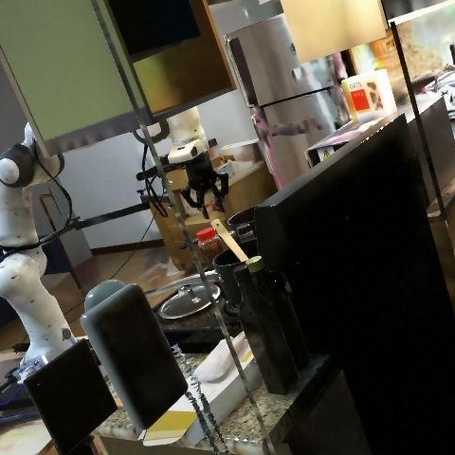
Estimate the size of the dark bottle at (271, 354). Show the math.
True span ≈ 24.2 cm
Opposite edges: (245, 282), (286, 395)
Span in the image = √((286 - 245)² + (395 - 282)²) = 120 px
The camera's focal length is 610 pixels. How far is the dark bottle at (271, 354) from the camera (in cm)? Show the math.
Distance from the camera = focal length · true span / span in the image = 610 · 24.2 / 120 = 123.0 cm
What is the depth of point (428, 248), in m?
1.879
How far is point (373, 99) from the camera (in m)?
2.192
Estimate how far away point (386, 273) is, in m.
1.618
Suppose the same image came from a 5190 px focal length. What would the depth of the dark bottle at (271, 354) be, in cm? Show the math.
Distance from the camera = focal length · true span / span in the image = 5190 · 24.2 / 120 = 1046.7 cm
